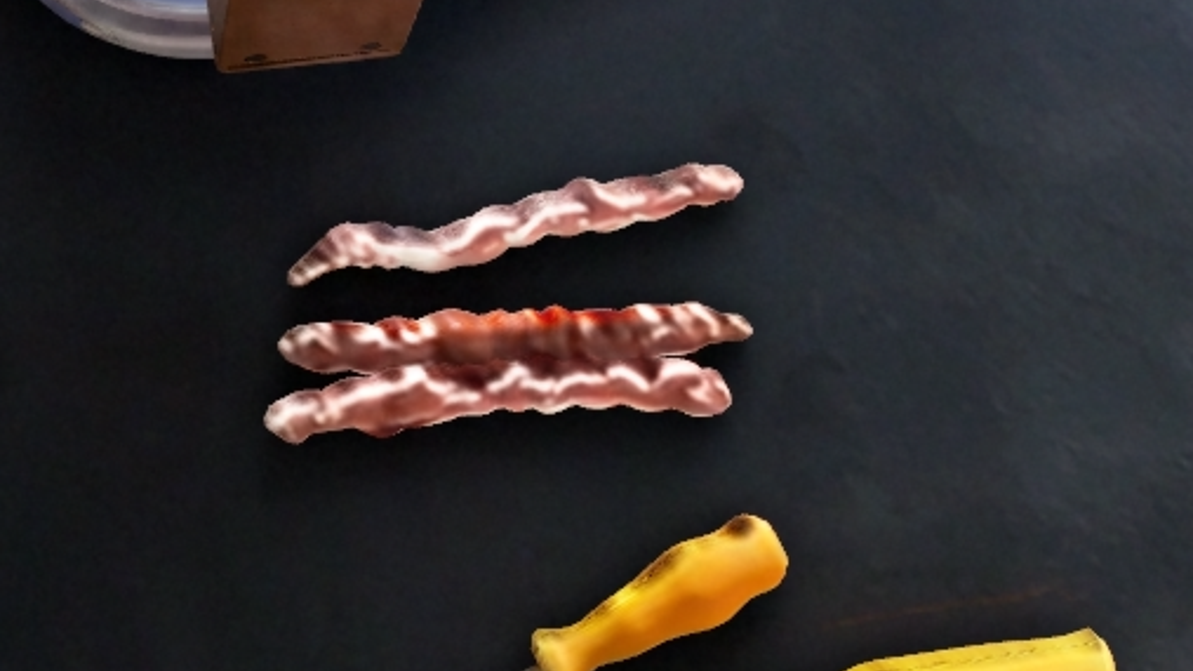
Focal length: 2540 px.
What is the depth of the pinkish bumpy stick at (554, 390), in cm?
72.2
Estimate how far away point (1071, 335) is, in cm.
73.9
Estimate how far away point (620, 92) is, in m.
0.752
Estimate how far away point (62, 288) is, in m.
0.740
